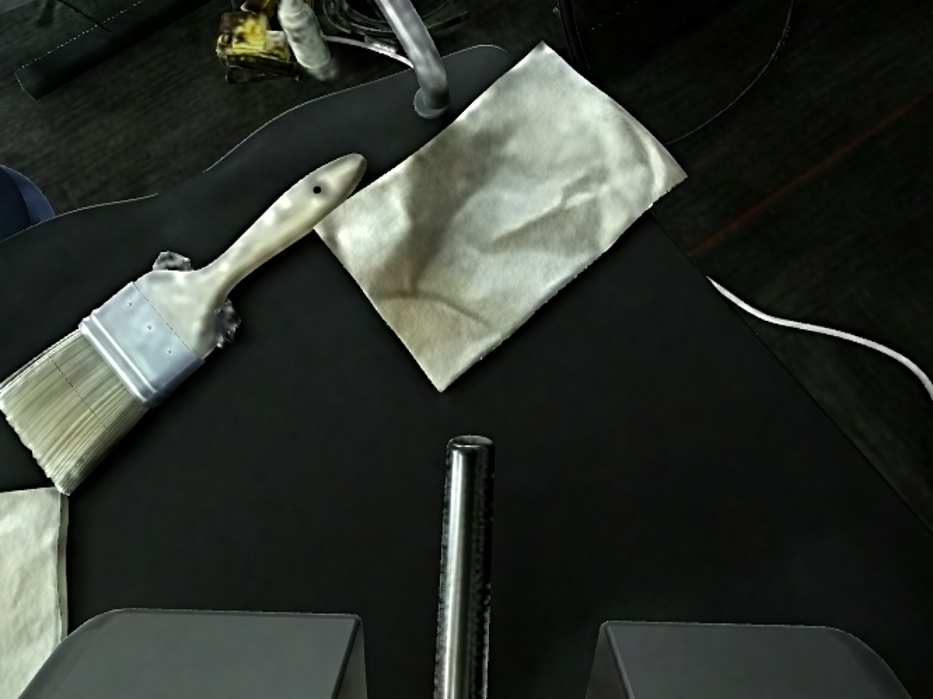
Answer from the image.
The distance between the lens and the wrinkled paper at (x=582, y=156) is 34 cm.
The distance between the lens and the paint brush at (x=86, y=404) is 32 cm.
Based on the photo, the length of the wrinkled paper at (x=582, y=156) is estimated at 16 cm.
